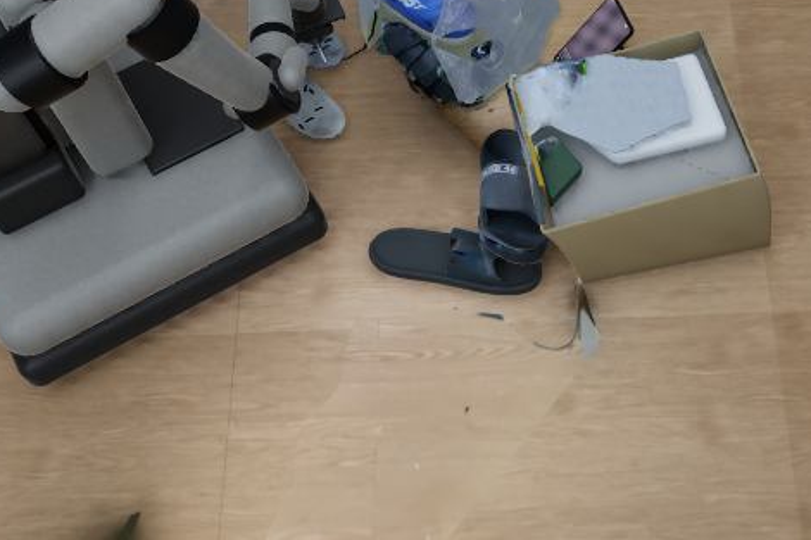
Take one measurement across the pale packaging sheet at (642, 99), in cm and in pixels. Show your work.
True span ≈ 28.1 cm
Edge pixels: (524, 130), (707, 83)
Span in the image = √((707 − 524)² + (130 − 83)²) = 189 px
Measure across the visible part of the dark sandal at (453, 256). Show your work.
True span ≈ 27.3 cm
Edge pixels: (371, 242), (543, 273)
Span in the image = √((543 − 371)² + (273 − 242)²) = 175 px
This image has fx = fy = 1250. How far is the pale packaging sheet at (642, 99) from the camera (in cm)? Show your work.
Distance = focal length × true span / span in the image = 1250 × 28.1 / 189 = 185.8 cm
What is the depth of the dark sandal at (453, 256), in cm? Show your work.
Distance = focal length × true span / span in the image = 1250 × 27.3 / 175 = 195.0 cm
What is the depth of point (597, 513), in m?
1.74
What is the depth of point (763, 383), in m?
1.82
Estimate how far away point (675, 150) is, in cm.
182.5
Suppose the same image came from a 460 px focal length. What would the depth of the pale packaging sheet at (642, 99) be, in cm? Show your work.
Distance = focal length × true span / span in the image = 460 × 28.1 / 189 = 68.4 cm
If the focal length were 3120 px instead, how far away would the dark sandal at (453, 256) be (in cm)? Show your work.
Distance = focal length × true span / span in the image = 3120 × 27.3 / 175 = 486.7 cm
